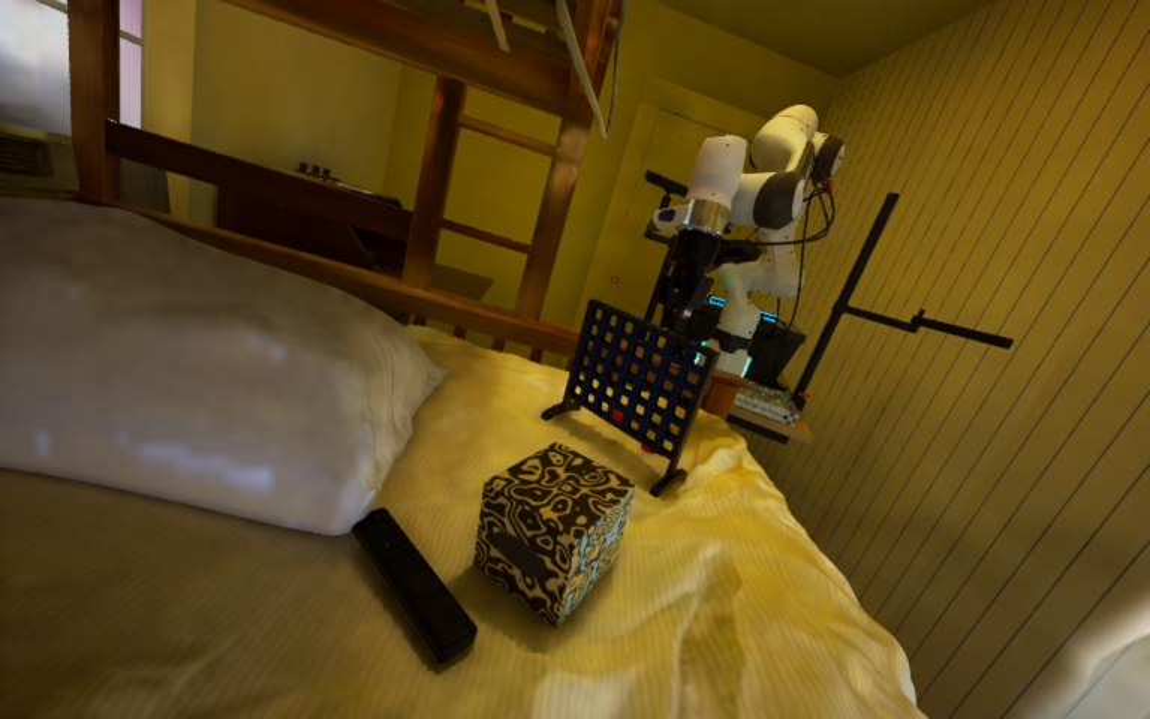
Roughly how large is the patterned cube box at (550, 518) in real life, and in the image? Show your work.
Actual span ≈ 16.2 cm
Opposite edges: (500, 584), (595, 461)
Span in the image = √((595 − 500)² + (584 − 461)²) = 155 px
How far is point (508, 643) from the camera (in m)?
0.371
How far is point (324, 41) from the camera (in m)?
1.747
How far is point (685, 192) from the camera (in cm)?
126.9
